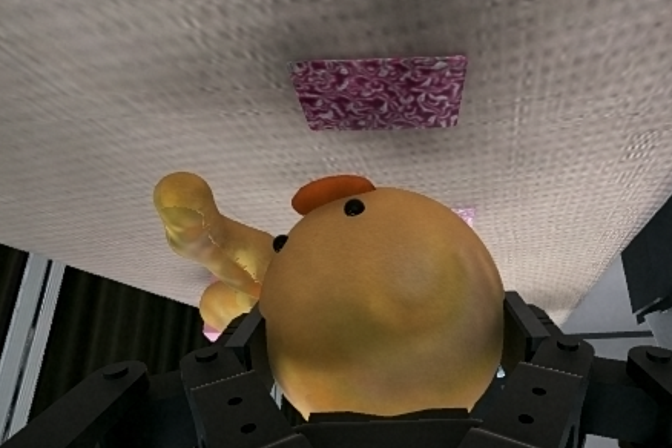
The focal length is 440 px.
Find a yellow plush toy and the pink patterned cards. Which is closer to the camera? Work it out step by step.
Yellow plush toy: at (382, 324), depth ≈ 11.2 cm
Pink patterned cards: at (358, 88), depth ≈ 22.9 cm
Depths: 11.2 < 22.9
Closer to the camera: yellow plush toy
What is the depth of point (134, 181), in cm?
32.4
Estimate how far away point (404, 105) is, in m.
0.243
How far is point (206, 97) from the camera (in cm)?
23.7
